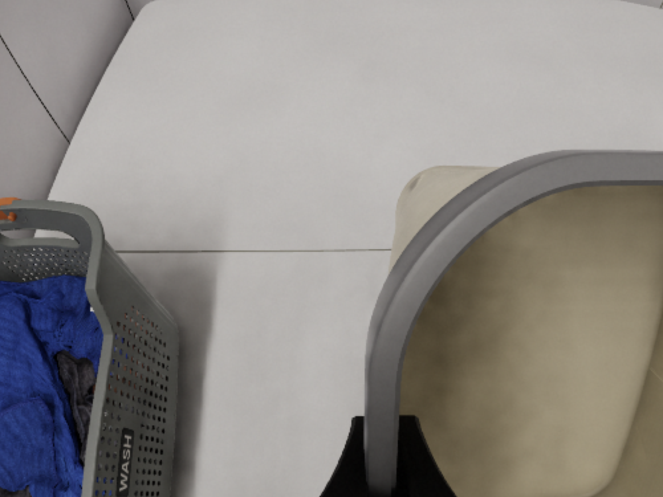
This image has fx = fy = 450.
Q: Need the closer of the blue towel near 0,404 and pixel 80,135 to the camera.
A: the blue towel near 0,404
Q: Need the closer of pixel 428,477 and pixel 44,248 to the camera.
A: pixel 428,477
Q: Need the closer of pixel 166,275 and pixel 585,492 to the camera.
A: pixel 585,492
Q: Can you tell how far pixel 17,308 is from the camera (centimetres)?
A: 39.9 cm
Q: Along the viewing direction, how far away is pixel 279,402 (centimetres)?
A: 43.4 cm
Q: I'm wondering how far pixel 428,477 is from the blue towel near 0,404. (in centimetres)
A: 45.7 cm
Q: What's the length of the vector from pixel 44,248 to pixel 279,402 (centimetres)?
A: 28.3 cm
